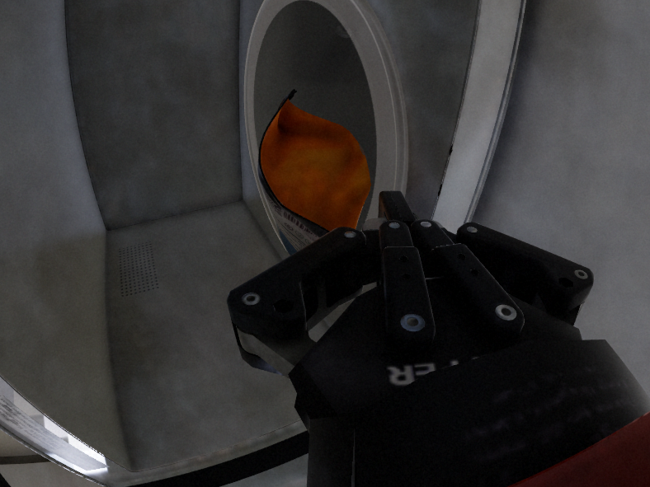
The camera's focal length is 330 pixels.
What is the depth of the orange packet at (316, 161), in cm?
20.9
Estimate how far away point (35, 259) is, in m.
0.15
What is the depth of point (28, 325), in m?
0.11
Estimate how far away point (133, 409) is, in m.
0.20
